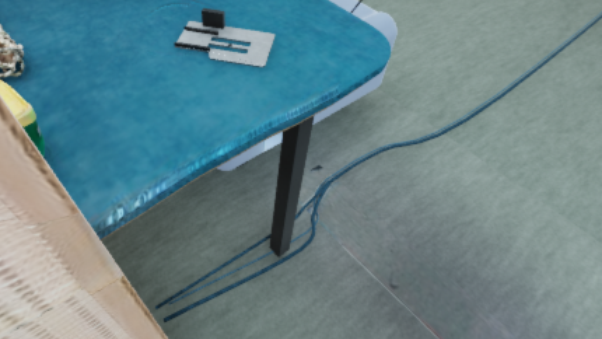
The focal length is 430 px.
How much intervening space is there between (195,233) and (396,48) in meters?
1.216

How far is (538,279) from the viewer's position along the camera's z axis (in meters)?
1.251

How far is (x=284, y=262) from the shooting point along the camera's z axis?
118.2 cm

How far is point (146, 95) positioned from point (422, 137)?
118.3cm

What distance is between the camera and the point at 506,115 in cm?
167.4

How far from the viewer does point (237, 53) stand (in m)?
0.603

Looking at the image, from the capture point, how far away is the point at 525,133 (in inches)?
63.82

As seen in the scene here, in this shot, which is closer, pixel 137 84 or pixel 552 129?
pixel 137 84

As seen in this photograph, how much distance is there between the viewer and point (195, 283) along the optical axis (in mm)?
1094

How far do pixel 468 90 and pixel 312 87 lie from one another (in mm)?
1347

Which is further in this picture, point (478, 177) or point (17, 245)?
point (478, 177)

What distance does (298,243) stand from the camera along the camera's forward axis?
4.020 ft

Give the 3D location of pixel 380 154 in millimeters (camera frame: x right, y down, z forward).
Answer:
(260, -53, 1475)

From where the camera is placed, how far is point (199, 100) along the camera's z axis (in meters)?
0.538

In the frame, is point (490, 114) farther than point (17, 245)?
Yes

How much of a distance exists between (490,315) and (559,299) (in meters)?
0.205

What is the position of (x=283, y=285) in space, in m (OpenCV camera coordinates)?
(-0.050, 0.300, 1.142)
